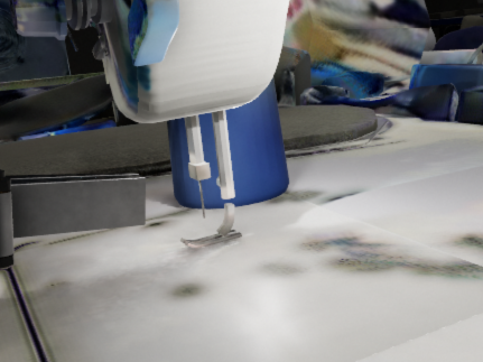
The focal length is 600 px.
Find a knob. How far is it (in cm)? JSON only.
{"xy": [31, 6], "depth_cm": 21.6}
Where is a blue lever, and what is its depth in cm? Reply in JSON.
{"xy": [159, 6], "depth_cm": 20.8}
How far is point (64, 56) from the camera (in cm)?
108.2
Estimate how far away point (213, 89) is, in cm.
25.6
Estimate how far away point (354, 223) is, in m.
0.325
